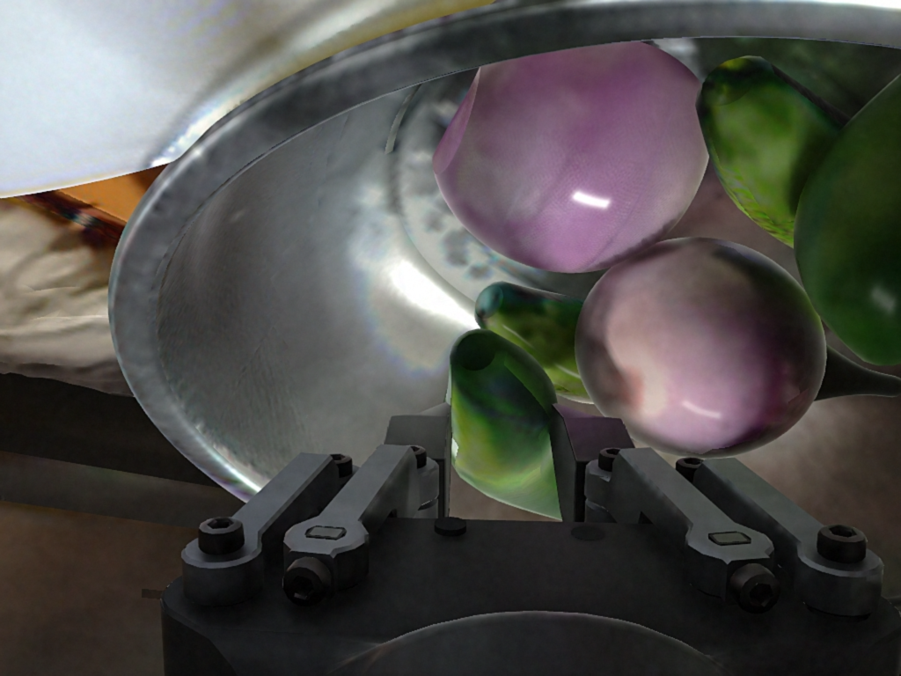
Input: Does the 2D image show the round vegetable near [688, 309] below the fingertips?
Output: no
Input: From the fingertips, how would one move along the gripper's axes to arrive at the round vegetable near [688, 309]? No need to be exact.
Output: right: 6 cm; up: 1 cm; forward: 6 cm
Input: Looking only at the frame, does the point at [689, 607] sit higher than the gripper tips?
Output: no
